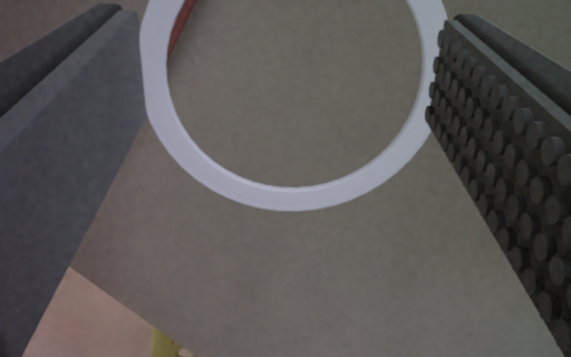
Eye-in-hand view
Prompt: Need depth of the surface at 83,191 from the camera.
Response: 71 mm.

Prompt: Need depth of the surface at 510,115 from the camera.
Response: 68 mm.

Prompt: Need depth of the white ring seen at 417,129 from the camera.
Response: 109 mm.

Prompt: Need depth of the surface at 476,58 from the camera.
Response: 83 mm.

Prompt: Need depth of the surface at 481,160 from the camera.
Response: 77 mm.

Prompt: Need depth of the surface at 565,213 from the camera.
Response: 56 mm.

